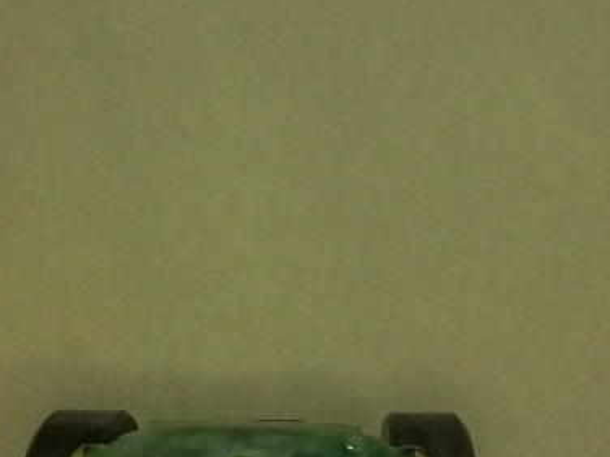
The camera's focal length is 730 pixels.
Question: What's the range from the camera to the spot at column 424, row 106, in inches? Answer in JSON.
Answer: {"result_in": 4.6}

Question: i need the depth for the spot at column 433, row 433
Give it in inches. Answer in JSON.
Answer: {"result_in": 4.2}

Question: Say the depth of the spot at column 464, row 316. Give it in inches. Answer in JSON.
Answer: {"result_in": 5.0}

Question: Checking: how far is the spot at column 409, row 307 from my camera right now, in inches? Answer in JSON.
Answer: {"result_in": 5.0}

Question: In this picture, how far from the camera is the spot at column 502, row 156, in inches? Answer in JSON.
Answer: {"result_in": 4.7}

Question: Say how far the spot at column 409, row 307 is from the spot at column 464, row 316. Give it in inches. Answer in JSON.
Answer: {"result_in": 0.4}

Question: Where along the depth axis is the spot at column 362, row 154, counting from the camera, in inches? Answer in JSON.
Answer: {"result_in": 4.7}

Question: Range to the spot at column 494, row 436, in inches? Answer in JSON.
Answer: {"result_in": 5.3}

